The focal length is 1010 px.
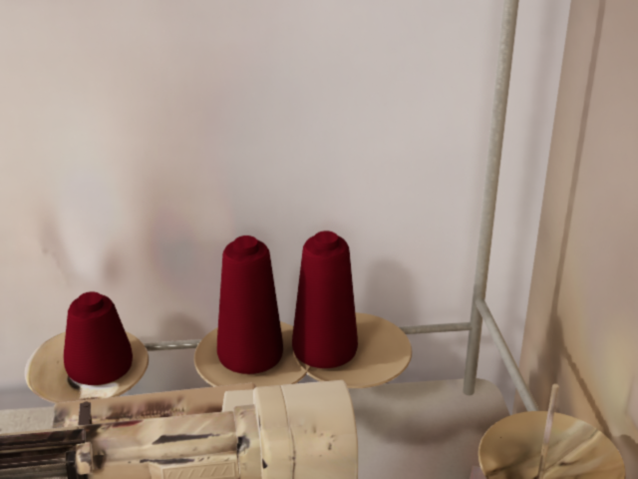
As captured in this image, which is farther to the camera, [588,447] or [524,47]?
[524,47]

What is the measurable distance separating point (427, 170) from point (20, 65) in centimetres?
38.4

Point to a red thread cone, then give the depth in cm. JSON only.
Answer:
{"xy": [258, 338], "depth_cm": 87.6}

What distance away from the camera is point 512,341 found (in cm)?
109.8

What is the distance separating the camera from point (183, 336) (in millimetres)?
1046

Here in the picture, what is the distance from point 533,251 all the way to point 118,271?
42.0cm

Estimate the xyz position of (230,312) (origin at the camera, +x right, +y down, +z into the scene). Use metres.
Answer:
(-0.076, 0.063, 0.867)

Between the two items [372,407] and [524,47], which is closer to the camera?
[524,47]

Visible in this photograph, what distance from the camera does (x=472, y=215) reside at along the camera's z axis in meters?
1.00

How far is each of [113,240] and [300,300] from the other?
0.694 feet

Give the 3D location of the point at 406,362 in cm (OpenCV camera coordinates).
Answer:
(7.8, 11.1, 90.9)

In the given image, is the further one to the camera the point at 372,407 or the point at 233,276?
the point at 372,407

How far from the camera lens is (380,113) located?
933 mm

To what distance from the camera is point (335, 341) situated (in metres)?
0.89

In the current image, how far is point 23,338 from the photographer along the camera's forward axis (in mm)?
1025

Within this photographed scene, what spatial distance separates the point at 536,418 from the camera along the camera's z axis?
2.633 ft

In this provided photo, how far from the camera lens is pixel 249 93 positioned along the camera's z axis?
90.8 cm

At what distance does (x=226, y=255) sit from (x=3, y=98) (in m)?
0.24
